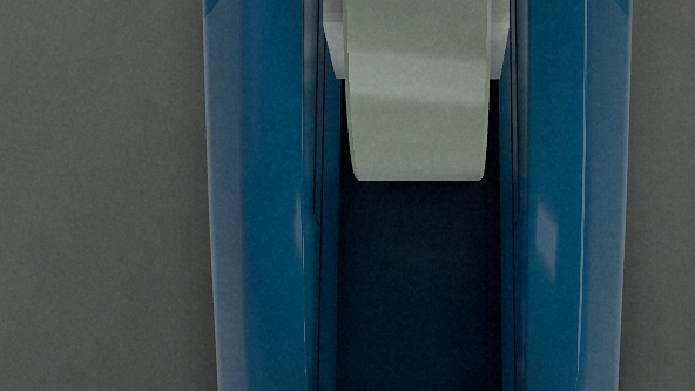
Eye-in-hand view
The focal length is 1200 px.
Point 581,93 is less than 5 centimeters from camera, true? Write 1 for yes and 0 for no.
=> 0
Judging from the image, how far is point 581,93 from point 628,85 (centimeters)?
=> Approx. 1.7 centimeters
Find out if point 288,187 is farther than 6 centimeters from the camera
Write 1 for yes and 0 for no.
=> 1
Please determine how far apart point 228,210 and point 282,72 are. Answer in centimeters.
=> Approx. 1.8 centimeters
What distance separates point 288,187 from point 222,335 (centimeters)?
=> Approx. 2.7 centimeters
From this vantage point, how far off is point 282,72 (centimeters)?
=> Approx. 12.6 centimeters
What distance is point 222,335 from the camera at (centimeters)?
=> Approx. 14.4 centimeters
